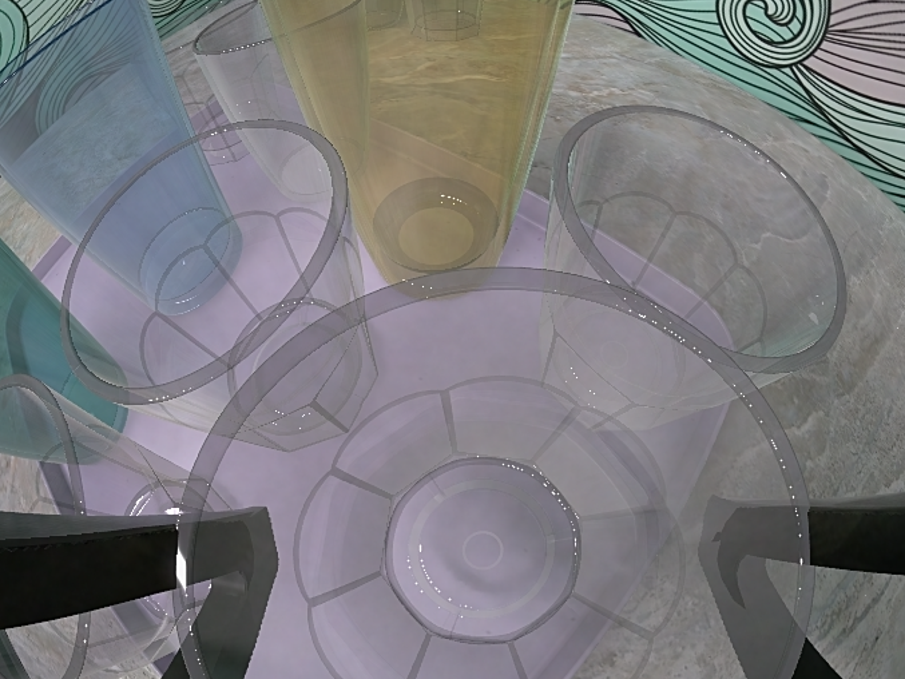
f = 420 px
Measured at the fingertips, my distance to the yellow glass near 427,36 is nine centimetres.
